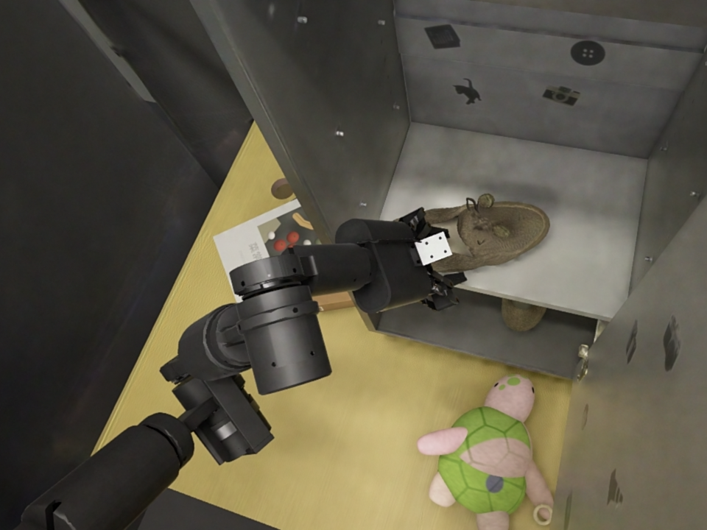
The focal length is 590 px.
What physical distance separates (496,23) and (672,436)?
0.520 metres

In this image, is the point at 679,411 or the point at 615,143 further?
the point at 615,143

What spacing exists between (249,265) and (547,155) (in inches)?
23.13

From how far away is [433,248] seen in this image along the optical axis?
0.643 m

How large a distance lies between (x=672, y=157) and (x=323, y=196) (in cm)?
42.0

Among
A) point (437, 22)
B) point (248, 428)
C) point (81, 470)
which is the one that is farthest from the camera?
point (437, 22)

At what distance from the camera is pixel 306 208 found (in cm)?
62.3

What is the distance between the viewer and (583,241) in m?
0.810

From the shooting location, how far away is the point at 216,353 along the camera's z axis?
1.790 feet

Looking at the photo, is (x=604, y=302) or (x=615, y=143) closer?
(x=604, y=302)

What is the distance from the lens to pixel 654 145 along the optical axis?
0.810m

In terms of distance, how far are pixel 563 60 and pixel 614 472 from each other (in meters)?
0.483

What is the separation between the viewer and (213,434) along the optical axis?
0.677 meters

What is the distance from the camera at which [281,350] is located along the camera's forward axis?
44.2 cm

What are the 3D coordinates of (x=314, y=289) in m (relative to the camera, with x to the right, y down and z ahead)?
(-0.032, 0.021, 0.501)

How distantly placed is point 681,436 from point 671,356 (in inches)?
2.96

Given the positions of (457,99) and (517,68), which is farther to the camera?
(457,99)

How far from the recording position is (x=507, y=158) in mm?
884

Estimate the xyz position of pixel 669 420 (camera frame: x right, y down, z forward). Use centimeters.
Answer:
(22.1, 10.9, 39.5)

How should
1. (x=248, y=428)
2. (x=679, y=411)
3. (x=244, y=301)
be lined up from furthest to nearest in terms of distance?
(x=248, y=428) → (x=244, y=301) → (x=679, y=411)

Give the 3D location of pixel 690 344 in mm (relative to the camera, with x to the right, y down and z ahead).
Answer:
(229, 54, 384)

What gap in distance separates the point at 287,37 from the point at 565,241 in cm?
51.1

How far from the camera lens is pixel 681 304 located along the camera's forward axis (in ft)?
1.388
